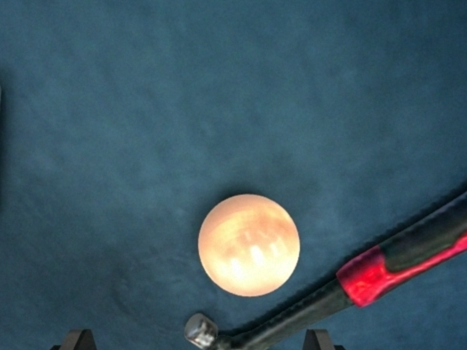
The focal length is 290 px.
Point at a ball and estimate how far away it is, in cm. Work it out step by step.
Location: (245, 254)
Edge pixels: (249, 194), (249, 296)
Size in the image = 296 − 194 = 102 px
True size ≈ 5.7 cm
Depth = focal length × true size ÷ size in the image = 290 × 5.7 ÷ 102 = 16.2 cm
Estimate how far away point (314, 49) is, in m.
0.159
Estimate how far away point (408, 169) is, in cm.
19.2
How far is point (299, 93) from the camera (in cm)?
17.0
